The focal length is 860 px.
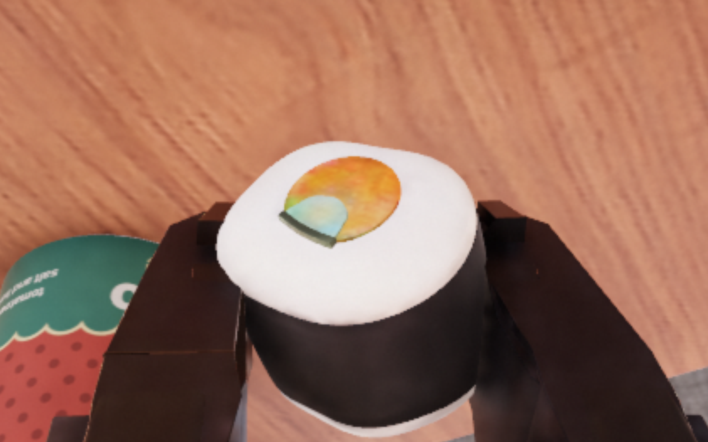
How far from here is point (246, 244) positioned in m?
0.108

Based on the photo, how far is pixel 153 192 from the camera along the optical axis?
203mm

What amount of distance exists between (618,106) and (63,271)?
0.437 ft

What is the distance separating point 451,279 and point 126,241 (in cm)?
12.9

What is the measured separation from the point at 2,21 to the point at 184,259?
8.5cm

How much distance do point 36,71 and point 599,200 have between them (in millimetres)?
133

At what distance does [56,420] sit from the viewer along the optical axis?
96 mm

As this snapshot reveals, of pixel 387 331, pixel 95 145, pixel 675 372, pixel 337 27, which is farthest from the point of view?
pixel 675 372

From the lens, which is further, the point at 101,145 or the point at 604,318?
the point at 101,145

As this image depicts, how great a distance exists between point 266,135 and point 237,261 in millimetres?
87

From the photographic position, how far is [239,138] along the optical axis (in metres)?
0.192

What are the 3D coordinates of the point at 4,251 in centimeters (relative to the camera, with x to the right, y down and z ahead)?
(-9.0, 0.8, 21.7)

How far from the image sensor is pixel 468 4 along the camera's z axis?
0.169 meters

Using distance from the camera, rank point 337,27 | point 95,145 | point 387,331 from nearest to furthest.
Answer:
1. point 387,331
2. point 337,27
3. point 95,145

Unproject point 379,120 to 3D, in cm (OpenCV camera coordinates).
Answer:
(0.5, -2.2, 19.0)

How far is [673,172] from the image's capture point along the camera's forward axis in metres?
0.205

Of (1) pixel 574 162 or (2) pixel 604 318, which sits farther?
(1) pixel 574 162

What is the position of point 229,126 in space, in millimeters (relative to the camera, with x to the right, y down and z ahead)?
(-28, -21, 189)

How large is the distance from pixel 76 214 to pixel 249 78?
0.201ft

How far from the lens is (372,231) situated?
10.4 centimetres

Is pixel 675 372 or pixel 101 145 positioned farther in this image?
pixel 675 372

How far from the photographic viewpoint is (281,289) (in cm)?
10.4

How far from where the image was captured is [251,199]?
0.373ft
